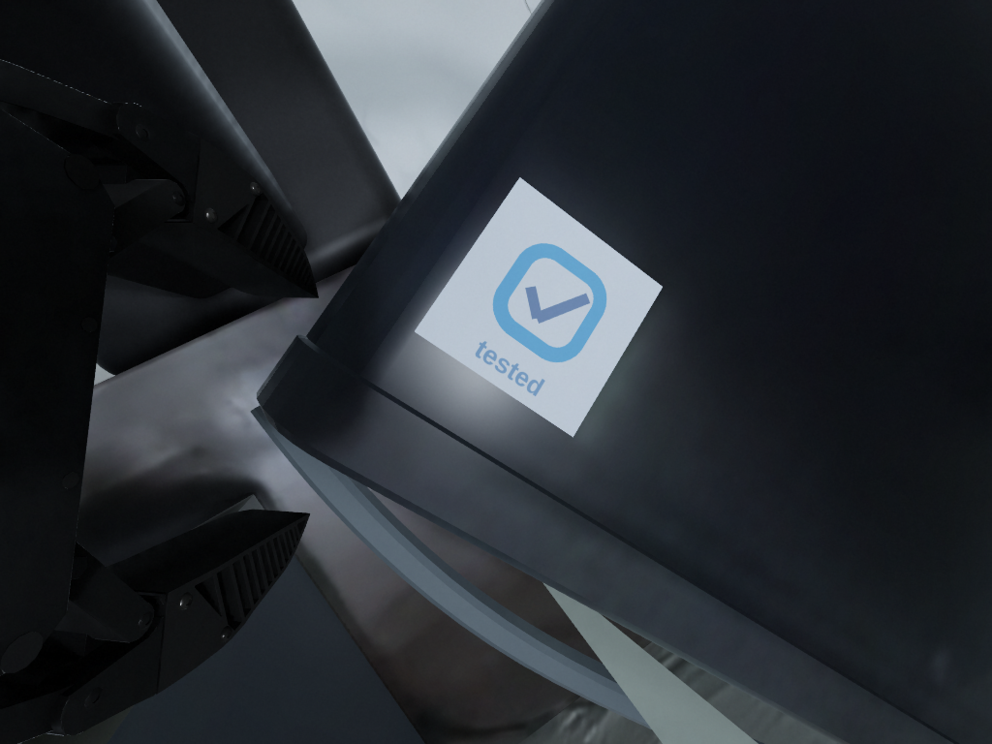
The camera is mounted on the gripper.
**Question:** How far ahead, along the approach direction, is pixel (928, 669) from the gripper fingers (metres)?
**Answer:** 0.014 metres.

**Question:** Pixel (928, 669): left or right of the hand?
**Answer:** Right.

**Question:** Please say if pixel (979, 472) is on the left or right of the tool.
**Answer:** Right.

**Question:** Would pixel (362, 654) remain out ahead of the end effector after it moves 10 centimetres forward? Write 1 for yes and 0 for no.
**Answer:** 1

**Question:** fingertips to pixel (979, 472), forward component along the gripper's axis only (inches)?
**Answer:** 0.4 inches.

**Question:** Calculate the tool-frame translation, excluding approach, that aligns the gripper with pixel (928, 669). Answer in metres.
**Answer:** Right: 0.247 metres, down: 0.102 metres.

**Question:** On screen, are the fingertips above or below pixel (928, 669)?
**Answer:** Above.

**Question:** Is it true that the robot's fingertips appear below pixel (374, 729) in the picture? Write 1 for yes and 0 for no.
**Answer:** 0.

